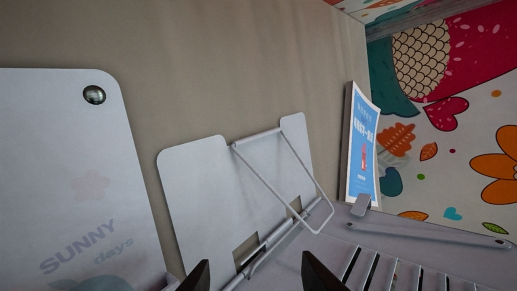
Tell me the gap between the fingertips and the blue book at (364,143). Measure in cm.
42.3 cm.
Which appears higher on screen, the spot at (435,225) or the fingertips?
The spot at (435,225).
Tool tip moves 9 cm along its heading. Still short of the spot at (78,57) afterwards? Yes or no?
No.
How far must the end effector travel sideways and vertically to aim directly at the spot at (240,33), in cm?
Left by 1.2 cm and up by 12.4 cm.
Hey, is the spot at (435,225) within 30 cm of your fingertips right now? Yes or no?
Yes.
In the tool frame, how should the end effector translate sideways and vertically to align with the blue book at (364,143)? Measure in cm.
Right by 23.4 cm and down by 4.9 cm.
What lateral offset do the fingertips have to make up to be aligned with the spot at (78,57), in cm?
Left by 9.4 cm.
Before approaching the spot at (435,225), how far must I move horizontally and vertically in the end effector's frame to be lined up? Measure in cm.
Right by 19.1 cm and down by 6.6 cm.
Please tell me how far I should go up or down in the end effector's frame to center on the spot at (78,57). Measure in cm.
Up by 9.4 cm.
